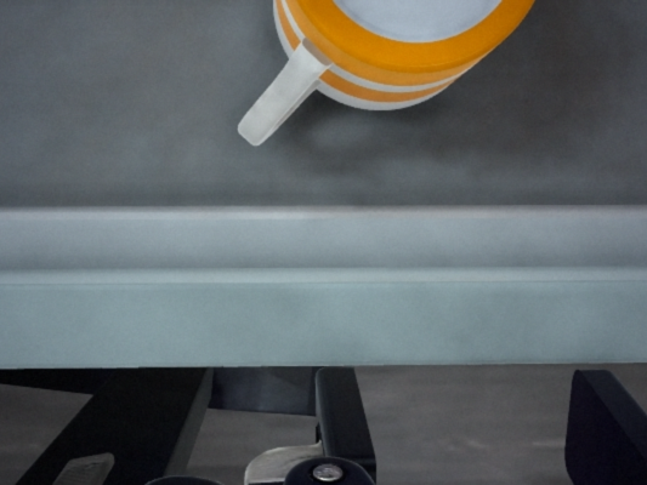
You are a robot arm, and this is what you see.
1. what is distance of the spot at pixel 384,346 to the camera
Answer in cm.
Roughly 18.0 cm
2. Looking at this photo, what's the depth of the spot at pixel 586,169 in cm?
Roughly 30.1 cm
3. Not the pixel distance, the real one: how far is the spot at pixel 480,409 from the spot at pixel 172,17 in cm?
Roughly 82.2 cm
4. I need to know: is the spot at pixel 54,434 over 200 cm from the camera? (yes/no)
No
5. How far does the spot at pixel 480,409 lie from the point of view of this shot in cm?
Roughly 103.1 cm
